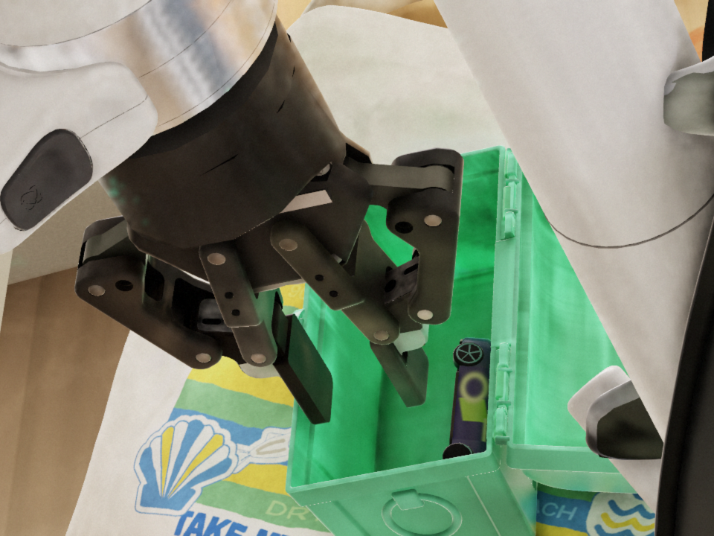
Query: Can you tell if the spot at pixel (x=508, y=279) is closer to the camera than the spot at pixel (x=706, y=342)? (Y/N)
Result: N
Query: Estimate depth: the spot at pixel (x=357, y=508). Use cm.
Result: 111.5 centimetres
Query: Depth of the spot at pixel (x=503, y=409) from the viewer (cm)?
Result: 108.7 centimetres
